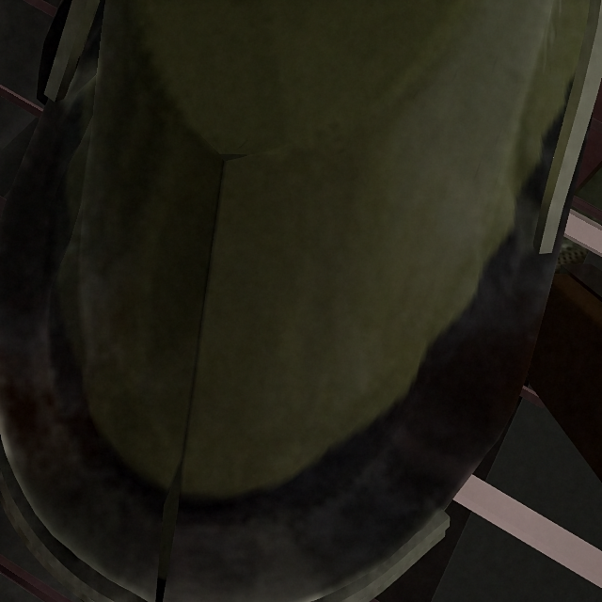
Estimate the camera's range to the spot at (412,533). Give it in m. -> 0.056 m
What is the direct line distance between the spot at (202,4) and the spot at (7,221)? Give it in m. -> 0.046 m
Which is the more distant of the spot at (202,4) and the spot at (7,221)? -> the spot at (7,221)
How far apart, point to point, are the spot at (516,568) and the spot at (538,376)? Give it in m. -> 0.210 m
How much distance separates the camera from the spot at (575,581)? Give it in m. -> 0.215 m
Work out which of the spot at (516,568) and the spot at (559,573) is closer to the camera. -> the spot at (559,573)
